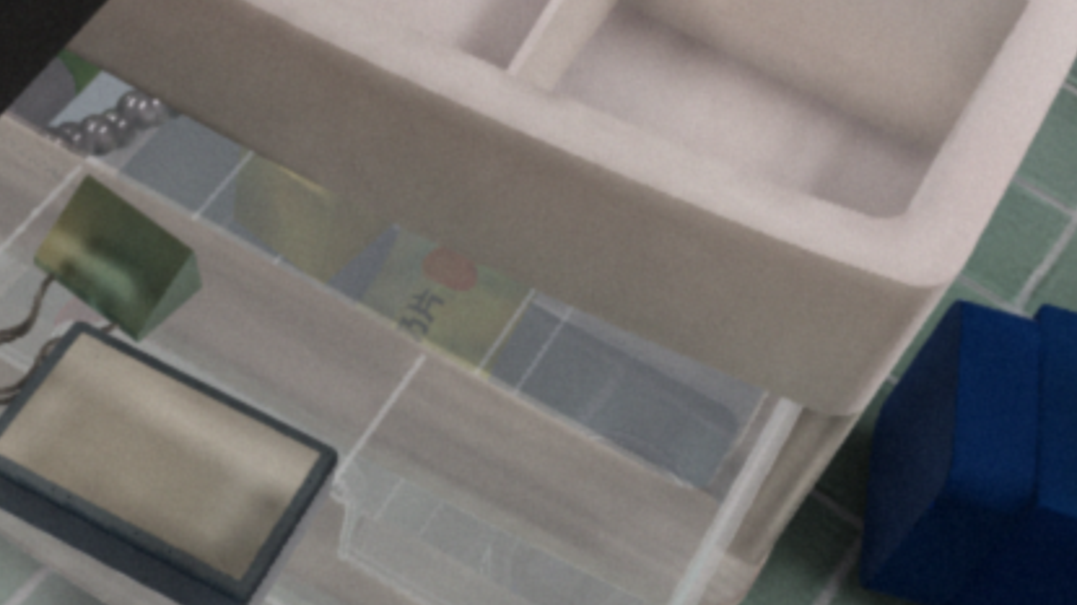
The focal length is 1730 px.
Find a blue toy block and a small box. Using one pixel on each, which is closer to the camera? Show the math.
Blue toy block: at (1047, 536), depth ≈ 40.3 cm
Small box: at (219, 530), depth ≈ 27.4 cm
Depths: 27.4 < 40.3
Answer: small box
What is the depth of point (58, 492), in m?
0.275
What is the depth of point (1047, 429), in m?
0.408
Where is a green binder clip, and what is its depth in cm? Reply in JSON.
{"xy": [136, 297], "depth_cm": 30.7}
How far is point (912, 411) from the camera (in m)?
0.445
